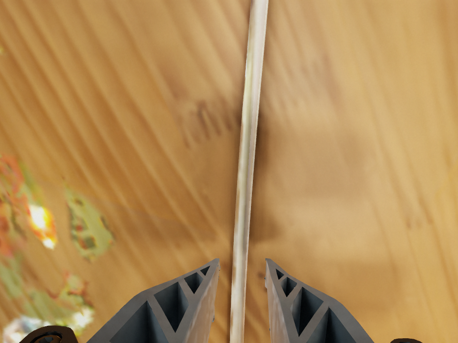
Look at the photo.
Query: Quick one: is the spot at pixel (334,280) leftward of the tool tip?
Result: no
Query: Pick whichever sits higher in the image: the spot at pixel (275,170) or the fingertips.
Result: In the image, the spot at pixel (275,170) appears higher than the fingertips.
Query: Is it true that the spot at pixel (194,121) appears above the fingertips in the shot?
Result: Yes.
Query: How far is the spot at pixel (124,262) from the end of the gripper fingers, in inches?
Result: Roughly 2.0 inches.
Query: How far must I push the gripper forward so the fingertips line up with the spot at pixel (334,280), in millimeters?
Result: Looks like 14 millimeters.
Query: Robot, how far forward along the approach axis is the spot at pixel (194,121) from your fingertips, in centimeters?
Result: Roughly 1.2 centimeters.
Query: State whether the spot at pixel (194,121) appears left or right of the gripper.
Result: Left!
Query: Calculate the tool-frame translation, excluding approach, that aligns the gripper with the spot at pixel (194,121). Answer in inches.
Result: It's 0.7 inches to the left and 2.3 inches up in the gripper's frame.
